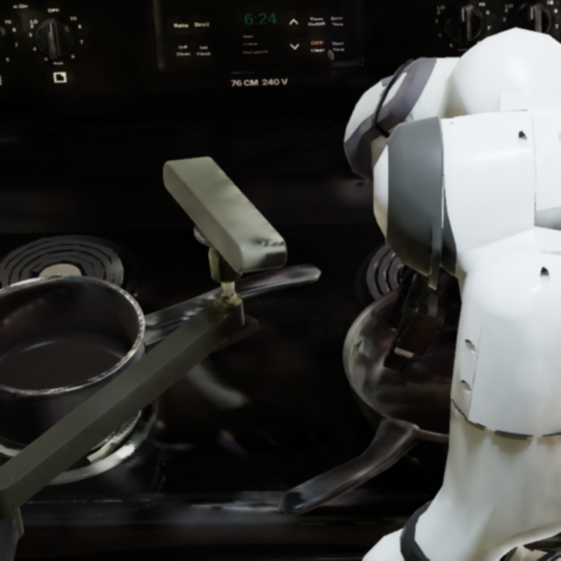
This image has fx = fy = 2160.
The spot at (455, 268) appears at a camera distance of 5 ft.
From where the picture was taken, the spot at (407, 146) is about 5 ft away.
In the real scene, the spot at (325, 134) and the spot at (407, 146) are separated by 3 ft, point to point.
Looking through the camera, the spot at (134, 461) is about 7 ft away.
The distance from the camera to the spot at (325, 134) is 8 ft.
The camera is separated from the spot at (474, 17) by 8 ft.
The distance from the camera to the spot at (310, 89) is 8 ft.
